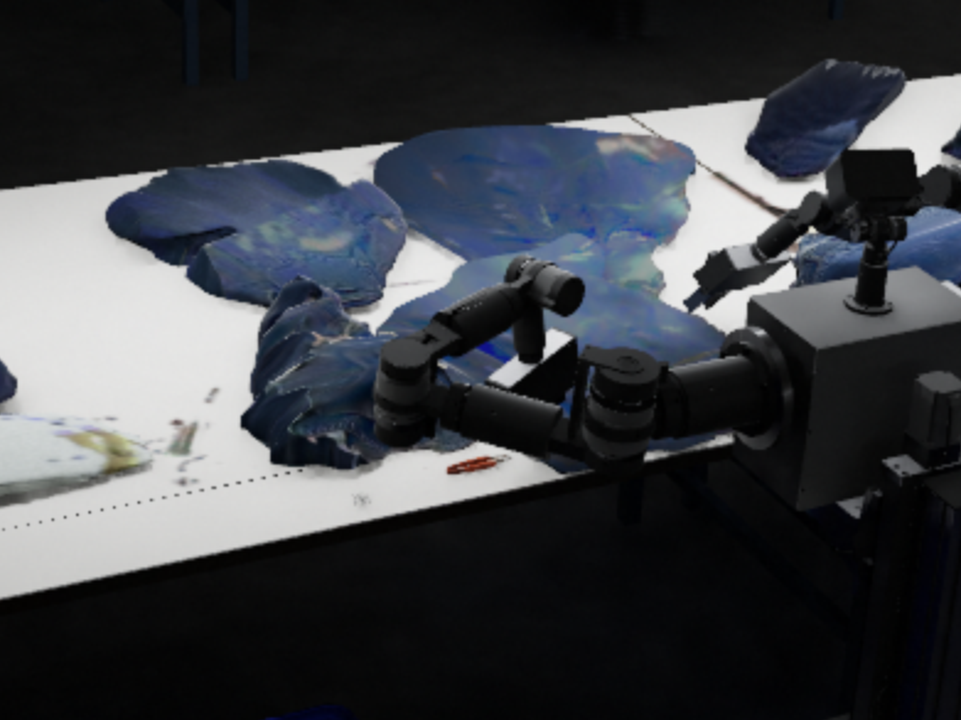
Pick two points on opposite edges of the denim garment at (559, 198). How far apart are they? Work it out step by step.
Real span ≈ 59.9 cm
Edges: (374, 166), (687, 221)
Span in pixels = √((687 - 374)² + (221 - 166)²) = 318 px
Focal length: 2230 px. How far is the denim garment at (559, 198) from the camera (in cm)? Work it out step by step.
Distance = focal length · real span / span in pixels = 2230 · 59.9 / 318 = 420.1 cm
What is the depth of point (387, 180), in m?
4.129
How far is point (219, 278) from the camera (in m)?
3.680
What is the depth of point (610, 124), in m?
4.603
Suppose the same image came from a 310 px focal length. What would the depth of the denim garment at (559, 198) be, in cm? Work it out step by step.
Distance = focal length · real span / span in pixels = 310 · 59.9 / 318 = 58.4 cm
